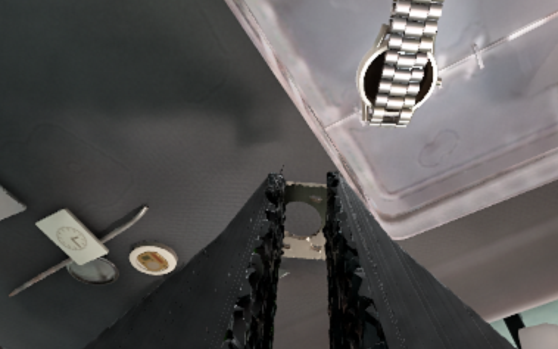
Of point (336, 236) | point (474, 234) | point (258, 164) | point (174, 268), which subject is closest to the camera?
point (336, 236)

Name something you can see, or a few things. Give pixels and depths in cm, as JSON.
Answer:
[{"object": "rectangular clock-face plate", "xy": [65, 221], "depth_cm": 16.9}, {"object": "round wristwatch", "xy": [392, 84], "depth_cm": 11.0}]

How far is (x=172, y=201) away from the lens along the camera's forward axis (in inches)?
6.45

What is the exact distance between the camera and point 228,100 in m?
0.131

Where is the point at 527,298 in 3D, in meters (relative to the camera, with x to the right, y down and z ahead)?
(0.129, 0.063, 0.172)

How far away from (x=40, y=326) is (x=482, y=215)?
25.6 cm

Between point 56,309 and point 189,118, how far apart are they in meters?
0.156

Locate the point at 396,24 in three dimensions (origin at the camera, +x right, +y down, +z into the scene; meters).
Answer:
(0.036, -0.045, 0.098)

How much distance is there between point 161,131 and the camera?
141mm

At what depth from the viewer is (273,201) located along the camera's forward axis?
3.13 inches

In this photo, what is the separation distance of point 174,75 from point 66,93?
40 millimetres

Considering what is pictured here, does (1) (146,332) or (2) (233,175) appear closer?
(1) (146,332)

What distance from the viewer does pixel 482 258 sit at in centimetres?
17.9

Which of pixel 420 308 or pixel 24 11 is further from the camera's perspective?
pixel 24 11

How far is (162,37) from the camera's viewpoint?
11.7cm

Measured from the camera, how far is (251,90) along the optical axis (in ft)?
0.419

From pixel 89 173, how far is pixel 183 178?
0.124 ft

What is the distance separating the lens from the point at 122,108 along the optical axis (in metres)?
0.135
